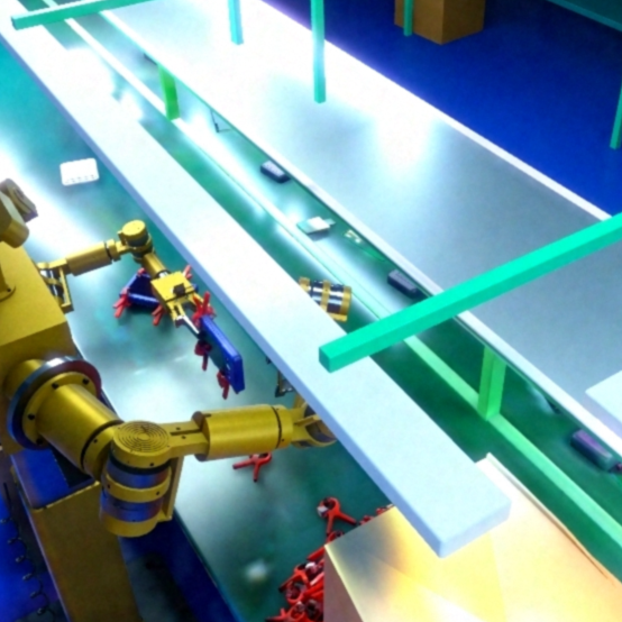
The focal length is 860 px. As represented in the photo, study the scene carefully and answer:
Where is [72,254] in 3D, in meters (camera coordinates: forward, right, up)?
(2.285, -0.626, 0.150)

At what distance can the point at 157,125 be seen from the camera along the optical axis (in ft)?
10.854

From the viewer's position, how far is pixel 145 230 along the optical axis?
229.2 centimetres

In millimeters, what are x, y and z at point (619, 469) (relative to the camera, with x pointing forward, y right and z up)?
(1957, 699, -360)

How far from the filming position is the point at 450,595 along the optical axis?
1191 mm

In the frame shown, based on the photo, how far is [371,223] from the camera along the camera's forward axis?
1.854 m

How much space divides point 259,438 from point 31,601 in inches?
57.04

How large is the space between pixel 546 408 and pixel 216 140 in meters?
1.678

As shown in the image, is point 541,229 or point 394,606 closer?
point 394,606

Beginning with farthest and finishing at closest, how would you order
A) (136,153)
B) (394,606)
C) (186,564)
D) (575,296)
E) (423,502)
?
(186,564)
(575,296)
(136,153)
(394,606)
(423,502)

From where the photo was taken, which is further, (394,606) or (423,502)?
(394,606)

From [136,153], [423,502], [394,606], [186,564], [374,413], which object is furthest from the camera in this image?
[186,564]

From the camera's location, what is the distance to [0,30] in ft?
5.779

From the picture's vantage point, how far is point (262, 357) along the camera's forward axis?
2292 mm

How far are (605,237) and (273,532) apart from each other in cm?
105.8

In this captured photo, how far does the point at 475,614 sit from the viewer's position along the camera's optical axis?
1172 mm

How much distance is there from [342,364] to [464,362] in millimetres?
1347

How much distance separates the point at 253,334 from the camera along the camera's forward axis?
41.00 inches

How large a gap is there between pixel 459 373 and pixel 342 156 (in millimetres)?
634

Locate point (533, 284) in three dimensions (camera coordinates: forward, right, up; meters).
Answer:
(1.676, 0.436, 0.052)

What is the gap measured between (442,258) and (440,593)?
2.453ft

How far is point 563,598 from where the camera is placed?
116.9 cm

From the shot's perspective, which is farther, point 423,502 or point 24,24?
point 24,24
